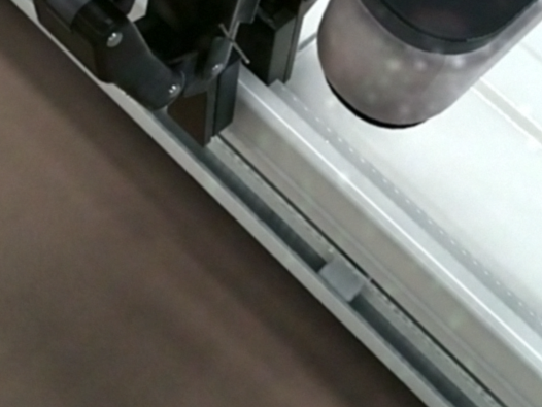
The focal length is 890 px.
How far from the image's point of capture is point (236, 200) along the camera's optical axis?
0.385 meters

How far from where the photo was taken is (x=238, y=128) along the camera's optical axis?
0.335m

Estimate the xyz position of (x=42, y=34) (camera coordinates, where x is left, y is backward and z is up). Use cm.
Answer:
(11.1, -43.2, 8.2)

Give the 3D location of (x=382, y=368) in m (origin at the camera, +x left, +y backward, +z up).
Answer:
(-0.048, -0.383, -0.070)

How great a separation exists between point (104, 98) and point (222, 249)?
0.093 m

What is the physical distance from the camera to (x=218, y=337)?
0.381m

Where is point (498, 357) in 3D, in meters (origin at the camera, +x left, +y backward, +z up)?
(-0.076, -0.300, -0.051)

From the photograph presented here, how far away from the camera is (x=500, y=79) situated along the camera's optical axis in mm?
356

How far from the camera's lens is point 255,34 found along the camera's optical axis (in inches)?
11.82

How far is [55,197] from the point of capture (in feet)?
1.307

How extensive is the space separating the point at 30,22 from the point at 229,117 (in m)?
0.163

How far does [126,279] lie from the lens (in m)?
0.387

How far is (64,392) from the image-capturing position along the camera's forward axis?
14.37 inches

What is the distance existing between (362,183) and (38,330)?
0.155 m

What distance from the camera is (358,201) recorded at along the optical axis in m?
0.305
